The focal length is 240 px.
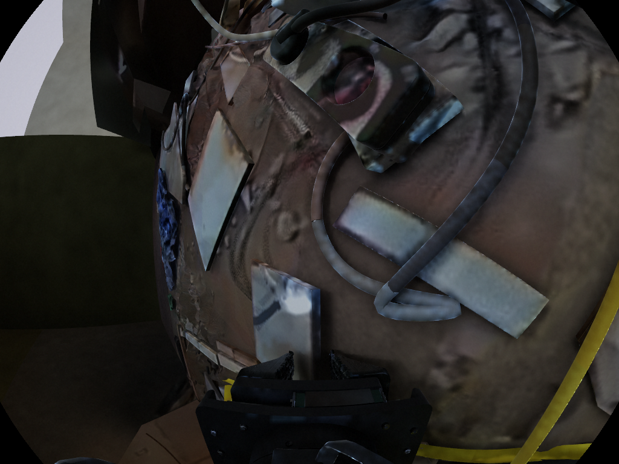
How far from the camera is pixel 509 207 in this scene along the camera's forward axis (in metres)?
0.091

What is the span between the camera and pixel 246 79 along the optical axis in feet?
0.847

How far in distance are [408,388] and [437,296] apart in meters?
0.072

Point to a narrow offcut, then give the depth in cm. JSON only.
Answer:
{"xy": [477, 283], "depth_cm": 9.6}

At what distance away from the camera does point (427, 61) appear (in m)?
0.116

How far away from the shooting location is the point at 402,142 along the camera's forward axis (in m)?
0.117

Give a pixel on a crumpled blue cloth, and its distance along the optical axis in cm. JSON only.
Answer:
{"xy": [168, 227], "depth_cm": 61.7}

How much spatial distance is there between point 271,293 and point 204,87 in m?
0.434

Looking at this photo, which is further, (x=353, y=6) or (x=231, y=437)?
(x=353, y=6)

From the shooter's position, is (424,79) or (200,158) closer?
(424,79)

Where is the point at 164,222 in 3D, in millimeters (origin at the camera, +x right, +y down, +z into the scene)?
(-422, -27, 623)

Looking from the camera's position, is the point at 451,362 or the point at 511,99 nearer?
the point at 511,99

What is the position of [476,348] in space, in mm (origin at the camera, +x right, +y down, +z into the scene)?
(90, 63, 99)

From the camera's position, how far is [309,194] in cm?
19.7

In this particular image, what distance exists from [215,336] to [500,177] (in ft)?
1.521

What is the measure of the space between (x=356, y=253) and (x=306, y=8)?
0.228 m

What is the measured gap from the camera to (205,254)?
37.9cm

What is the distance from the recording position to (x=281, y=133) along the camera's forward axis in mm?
219

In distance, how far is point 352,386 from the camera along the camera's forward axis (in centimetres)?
9.4
